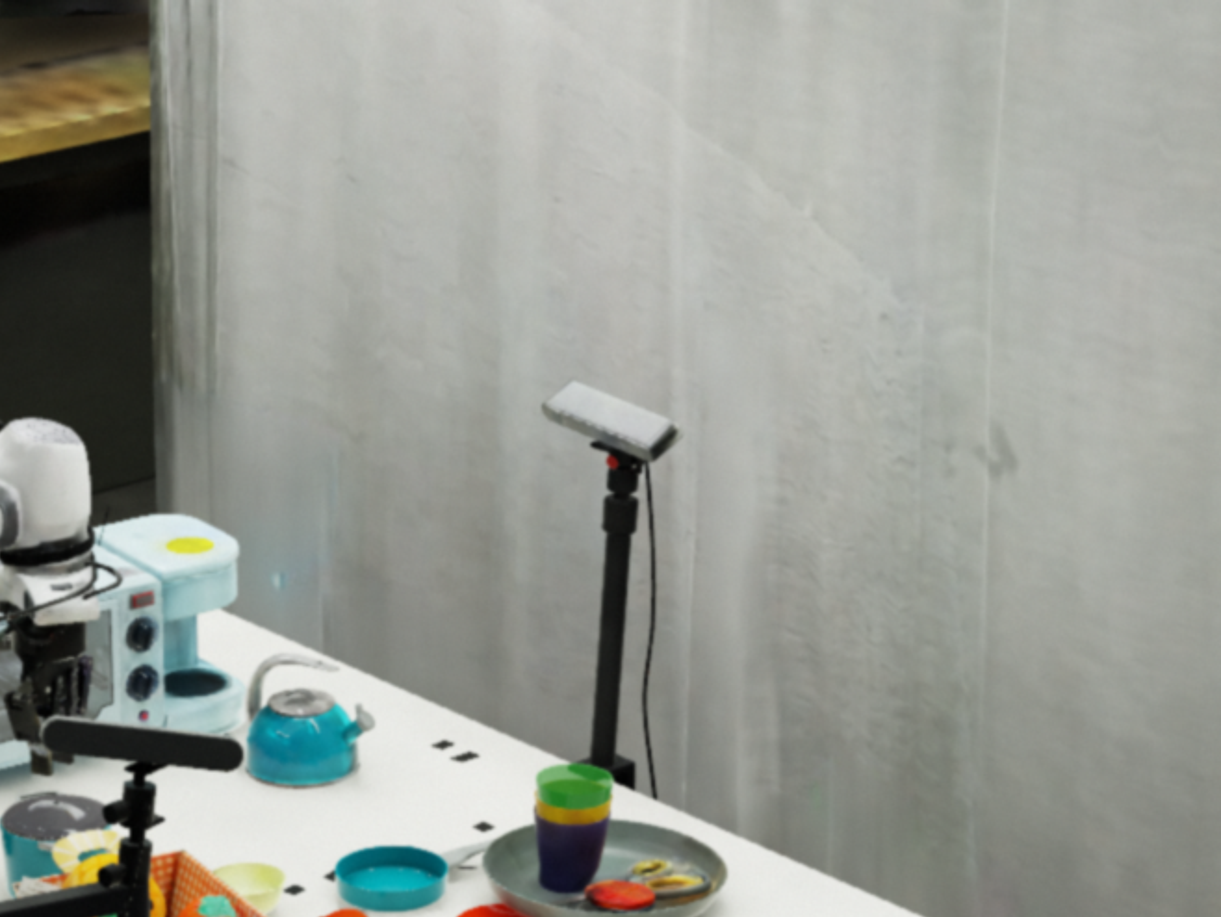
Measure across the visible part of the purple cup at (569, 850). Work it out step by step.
Actual size: about 6.5 cm
Opposite edges: (538, 847), (602, 854)
Size in pixels = sqrt((602 - 538)^2 + (854 - 847)^2) = 64 px
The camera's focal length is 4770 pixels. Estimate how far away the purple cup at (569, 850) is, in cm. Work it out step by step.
Distance from the camera = focal length * actual size / size in pixels = 4770 * 6.5 / 64 = 484.5 cm
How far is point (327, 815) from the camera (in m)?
5.001
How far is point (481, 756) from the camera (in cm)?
515.0
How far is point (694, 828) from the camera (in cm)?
496.7
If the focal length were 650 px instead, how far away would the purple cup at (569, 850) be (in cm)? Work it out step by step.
Distance from the camera = focal length * actual size / size in pixels = 650 * 6.5 / 64 = 66.0 cm
